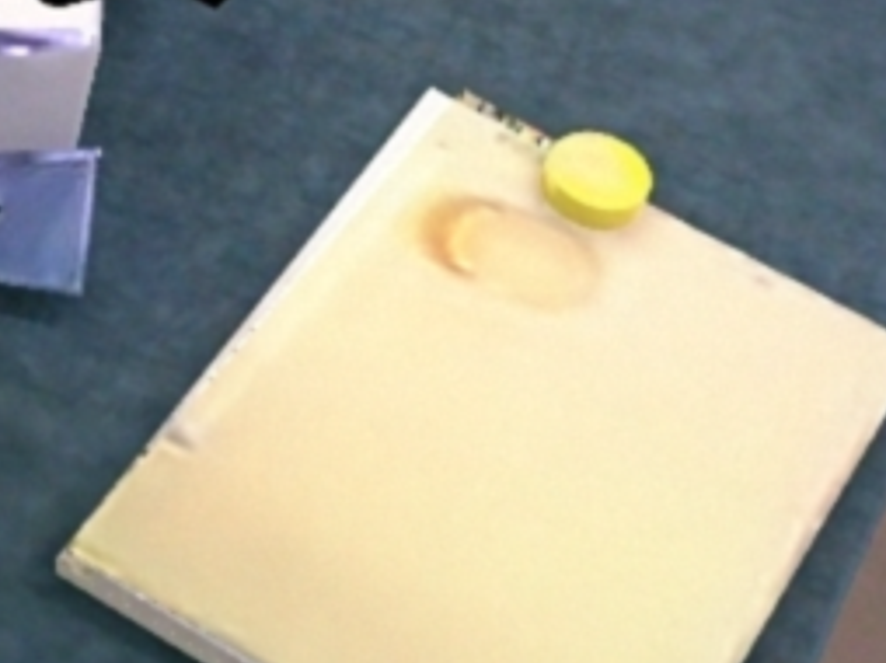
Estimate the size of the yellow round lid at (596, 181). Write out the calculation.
Physical size ~ 4.3 cm
Opposite edges: (548, 157), (645, 205)
Size in the image = sqrt((645 - 548)**2 + (205 - 157)**2) = 108 px
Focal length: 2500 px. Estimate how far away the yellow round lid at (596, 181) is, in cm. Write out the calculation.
Depth = focal length * physical size / size in the image = 2500 * 4.3 / 108 = 99.5 cm
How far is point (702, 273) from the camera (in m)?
1.004
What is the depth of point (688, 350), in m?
0.976
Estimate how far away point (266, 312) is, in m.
0.956
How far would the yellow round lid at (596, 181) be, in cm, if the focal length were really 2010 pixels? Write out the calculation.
Depth = focal length * physical size / size in the image = 2010 * 4.3 / 108 = 80.0 cm
